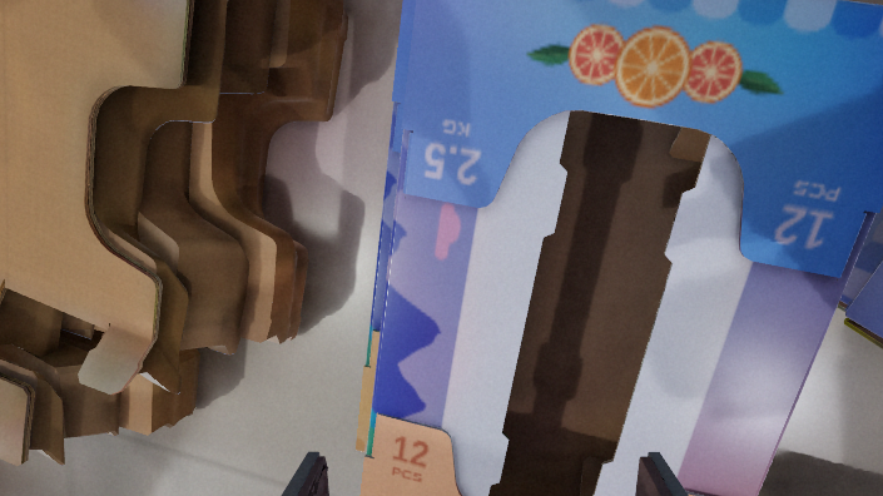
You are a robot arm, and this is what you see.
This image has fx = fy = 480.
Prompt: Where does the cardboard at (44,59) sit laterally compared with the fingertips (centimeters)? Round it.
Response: left by 28 centimeters

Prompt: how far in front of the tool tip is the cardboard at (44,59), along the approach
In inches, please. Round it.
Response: ~8 inches

